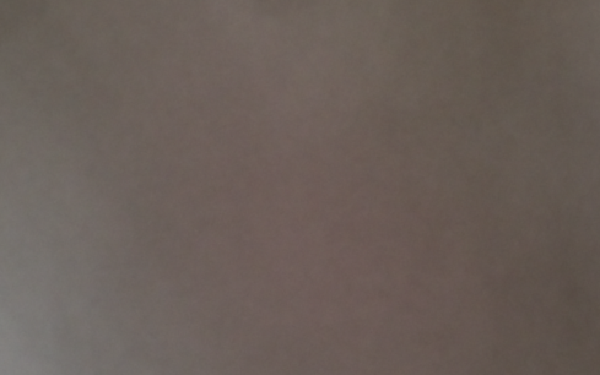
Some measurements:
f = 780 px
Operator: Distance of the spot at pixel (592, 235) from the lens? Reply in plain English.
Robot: The depth is 11.5 in.
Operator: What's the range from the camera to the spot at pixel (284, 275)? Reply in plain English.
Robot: It's 11.0 in away.
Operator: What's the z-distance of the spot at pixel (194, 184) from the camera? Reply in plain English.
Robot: The depth is 10.9 in.
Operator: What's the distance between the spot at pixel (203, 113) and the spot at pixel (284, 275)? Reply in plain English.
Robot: Just about 2.5 in.
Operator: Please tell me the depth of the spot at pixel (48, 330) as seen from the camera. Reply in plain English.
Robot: 10.7 in from the camera.
